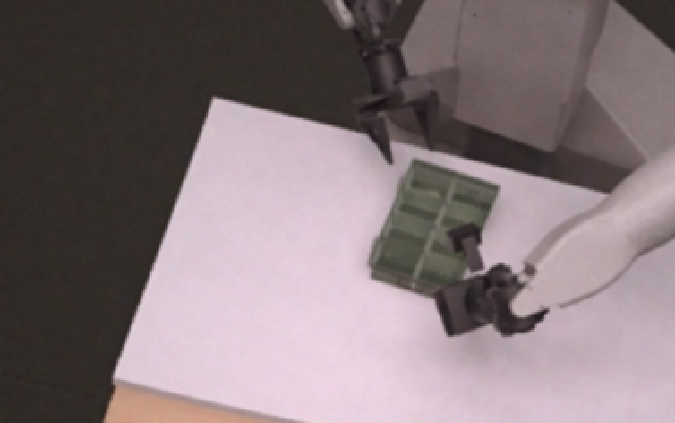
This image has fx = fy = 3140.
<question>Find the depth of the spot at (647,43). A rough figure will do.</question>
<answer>about 16 ft</answer>
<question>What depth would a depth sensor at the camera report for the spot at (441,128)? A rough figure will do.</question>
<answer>about 16 ft</answer>
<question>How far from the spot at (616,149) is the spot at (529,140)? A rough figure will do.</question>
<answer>about 1 ft</answer>
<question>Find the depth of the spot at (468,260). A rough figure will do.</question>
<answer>about 14 ft</answer>
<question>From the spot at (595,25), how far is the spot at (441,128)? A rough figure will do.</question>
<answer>about 2 ft</answer>
